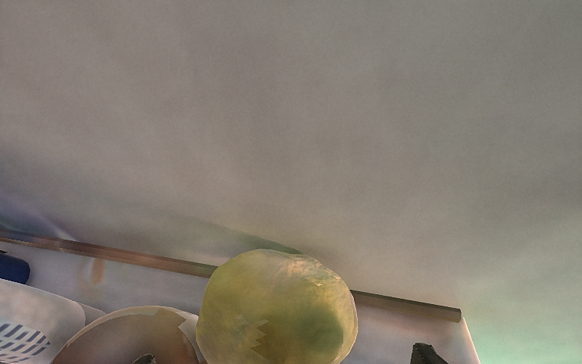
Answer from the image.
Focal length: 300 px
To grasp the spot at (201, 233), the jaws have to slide left.
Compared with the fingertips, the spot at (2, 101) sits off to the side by 0.07 m left.
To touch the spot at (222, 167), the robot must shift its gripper 0.02 m left, 0.06 m up and 0.02 m forward.
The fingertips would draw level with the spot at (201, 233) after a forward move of 0.04 m.
